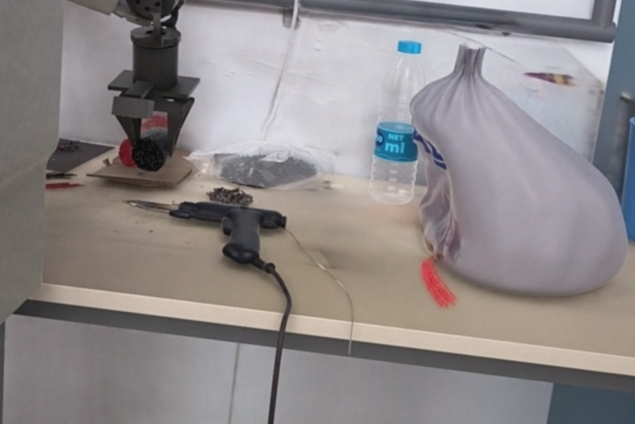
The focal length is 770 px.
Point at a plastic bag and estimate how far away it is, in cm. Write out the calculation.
Location: (500, 220)
Opposite edges: (411, 99), (587, 290)
Span in pixels = √((587 − 411)² + (290 − 99)²) = 260 px
Actual span ≈ 28.7 cm
Distance from the camera = focal length × actual span / span in pixels = 770 × 28.7 / 260 = 85.0 cm
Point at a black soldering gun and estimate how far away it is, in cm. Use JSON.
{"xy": [241, 225], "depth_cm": 87.1}
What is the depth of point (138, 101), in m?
0.903
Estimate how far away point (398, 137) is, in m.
1.049
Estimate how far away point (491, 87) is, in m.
0.893
